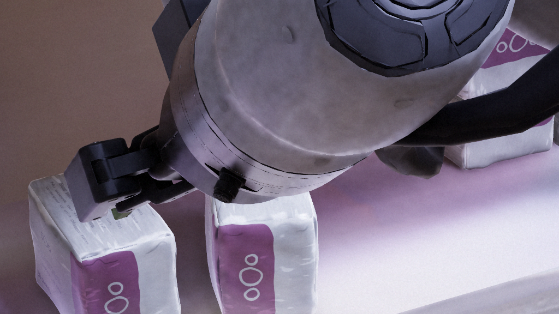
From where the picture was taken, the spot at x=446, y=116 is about 56 cm away.
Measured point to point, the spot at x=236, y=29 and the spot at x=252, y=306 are 43 cm apart.
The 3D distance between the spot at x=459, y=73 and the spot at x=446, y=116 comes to 5 cm.
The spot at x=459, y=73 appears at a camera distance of 50 cm.
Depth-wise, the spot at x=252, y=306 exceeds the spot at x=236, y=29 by 41 cm.
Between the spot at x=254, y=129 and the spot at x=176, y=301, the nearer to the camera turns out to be the spot at x=254, y=129.
